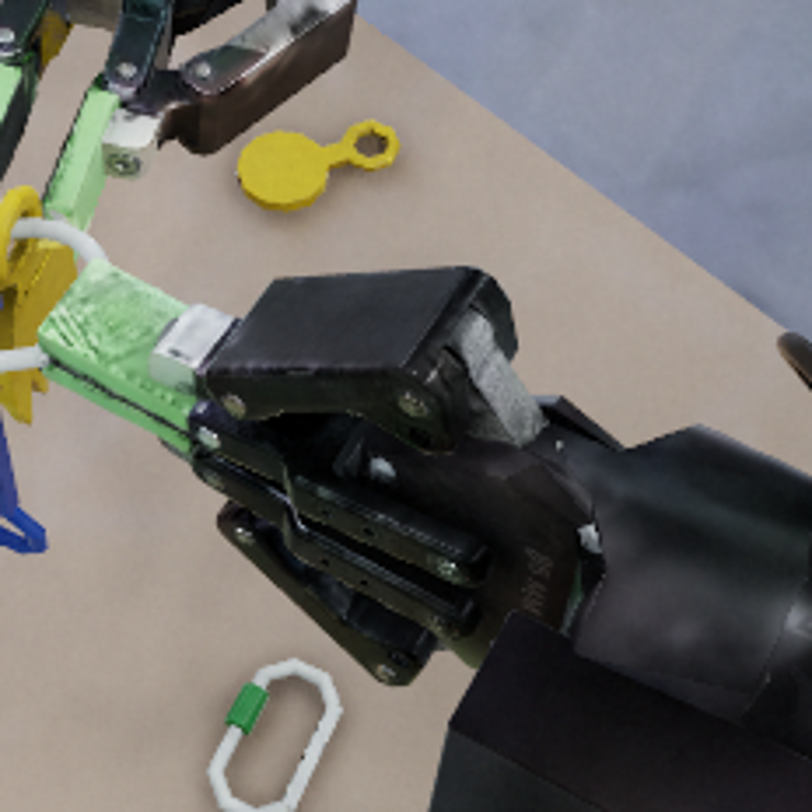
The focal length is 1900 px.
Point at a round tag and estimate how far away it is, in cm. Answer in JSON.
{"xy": [299, 159], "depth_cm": 76.9}
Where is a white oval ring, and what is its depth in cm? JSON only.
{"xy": [246, 715], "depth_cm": 64.4}
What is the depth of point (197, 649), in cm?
66.7
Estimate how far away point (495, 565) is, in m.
0.36
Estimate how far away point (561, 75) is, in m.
1.92
